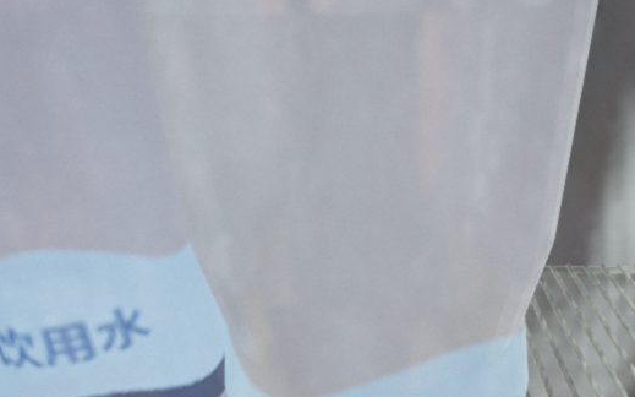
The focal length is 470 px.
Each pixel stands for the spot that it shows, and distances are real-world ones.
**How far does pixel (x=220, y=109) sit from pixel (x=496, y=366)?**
Roughly 5.0 cm.

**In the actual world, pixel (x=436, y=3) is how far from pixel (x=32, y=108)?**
Roughly 6.8 cm.

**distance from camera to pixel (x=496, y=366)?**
Roughly 6.2 cm.

